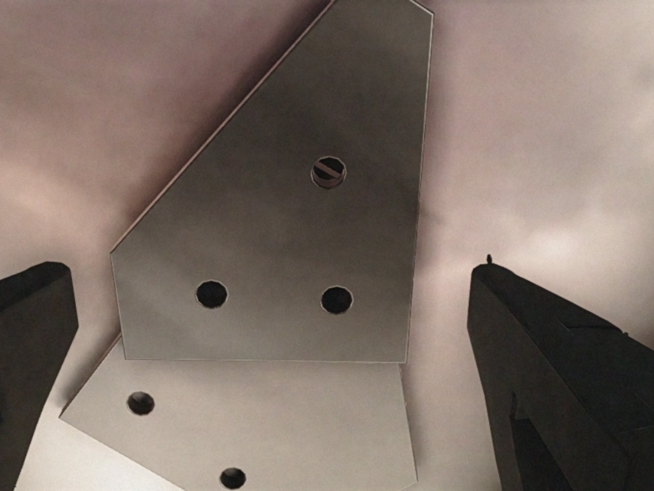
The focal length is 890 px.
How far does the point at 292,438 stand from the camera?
0.16 meters

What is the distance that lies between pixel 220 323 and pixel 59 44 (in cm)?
5.0

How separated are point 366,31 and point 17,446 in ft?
0.24

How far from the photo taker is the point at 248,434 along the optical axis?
15.9 centimetres

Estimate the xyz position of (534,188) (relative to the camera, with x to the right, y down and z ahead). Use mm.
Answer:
(34, -9, 143)

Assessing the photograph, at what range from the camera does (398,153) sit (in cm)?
13.2

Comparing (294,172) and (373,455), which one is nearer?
(294,172)

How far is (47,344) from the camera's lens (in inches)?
4.94

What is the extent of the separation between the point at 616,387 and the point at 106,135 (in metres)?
0.09

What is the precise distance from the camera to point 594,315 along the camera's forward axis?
4.32 inches

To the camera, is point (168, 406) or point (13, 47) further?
point (168, 406)

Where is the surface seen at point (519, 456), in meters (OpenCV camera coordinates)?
(0.024, 0.026, 0.109)

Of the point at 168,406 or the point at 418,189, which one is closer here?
the point at 418,189

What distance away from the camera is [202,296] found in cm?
14.5

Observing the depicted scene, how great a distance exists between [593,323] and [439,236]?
0.143 feet

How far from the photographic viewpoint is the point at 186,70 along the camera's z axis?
0.14 metres

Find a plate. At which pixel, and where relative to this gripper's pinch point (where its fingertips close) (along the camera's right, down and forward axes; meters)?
(327,233), offset (0.009, -0.013, 0.006)

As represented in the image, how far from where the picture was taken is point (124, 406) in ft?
0.51
